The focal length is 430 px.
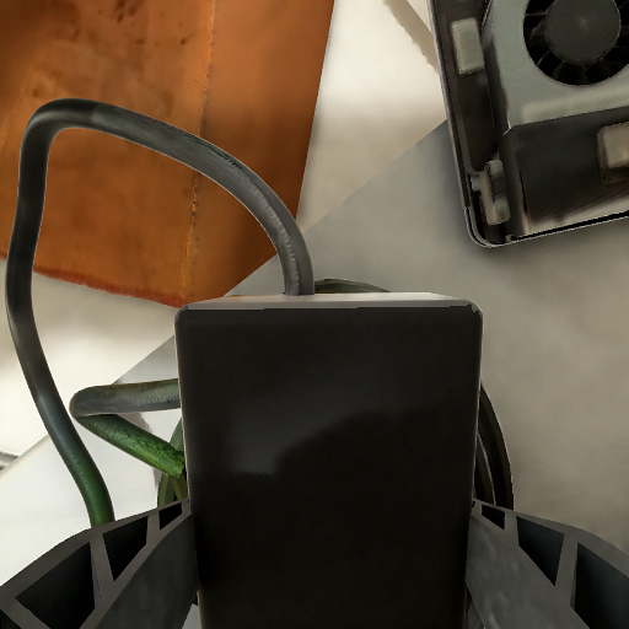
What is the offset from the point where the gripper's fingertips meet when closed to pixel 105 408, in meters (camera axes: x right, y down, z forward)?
(-0.059, -0.022, 0.002)

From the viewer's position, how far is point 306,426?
0.266 feet

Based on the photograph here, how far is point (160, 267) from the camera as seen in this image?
0.863 feet

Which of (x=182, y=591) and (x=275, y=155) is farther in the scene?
(x=275, y=155)

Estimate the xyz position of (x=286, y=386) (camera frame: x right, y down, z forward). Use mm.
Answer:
(-5, 13, 80)

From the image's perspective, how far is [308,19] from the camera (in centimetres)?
24.7

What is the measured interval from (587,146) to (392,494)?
0.12 m

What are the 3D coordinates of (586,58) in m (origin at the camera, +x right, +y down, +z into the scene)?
(0.085, -0.080, 0.135)

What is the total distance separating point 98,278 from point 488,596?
0.26 m

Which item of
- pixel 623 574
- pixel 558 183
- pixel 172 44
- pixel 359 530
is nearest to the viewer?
pixel 623 574

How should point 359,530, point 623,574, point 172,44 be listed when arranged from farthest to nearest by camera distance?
point 172,44 > point 359,530 > point 623,574

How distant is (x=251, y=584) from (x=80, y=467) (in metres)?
0.09

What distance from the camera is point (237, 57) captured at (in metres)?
0.25

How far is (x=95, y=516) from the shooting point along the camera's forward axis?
0.469 ft

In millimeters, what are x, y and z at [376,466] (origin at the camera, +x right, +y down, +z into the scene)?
(12, 29, 82)

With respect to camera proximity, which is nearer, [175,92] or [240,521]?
[240,521]

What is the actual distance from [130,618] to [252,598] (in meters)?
0.03

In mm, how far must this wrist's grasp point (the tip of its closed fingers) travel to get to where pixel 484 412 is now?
50

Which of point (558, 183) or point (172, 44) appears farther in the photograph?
point (172, 44)

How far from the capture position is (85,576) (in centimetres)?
7.3

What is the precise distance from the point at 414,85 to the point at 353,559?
25.2cm

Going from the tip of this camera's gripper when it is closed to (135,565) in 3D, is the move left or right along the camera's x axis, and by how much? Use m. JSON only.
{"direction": "left", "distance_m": 0.032}

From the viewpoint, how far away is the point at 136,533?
84 millimetres

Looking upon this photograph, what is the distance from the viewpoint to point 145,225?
0.854ft

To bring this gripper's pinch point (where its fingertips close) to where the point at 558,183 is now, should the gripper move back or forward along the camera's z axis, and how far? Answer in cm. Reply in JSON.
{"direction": "forward", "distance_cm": 2.4}

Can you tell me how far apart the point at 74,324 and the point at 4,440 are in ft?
0.30

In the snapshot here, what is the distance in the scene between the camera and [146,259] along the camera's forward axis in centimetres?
26.3
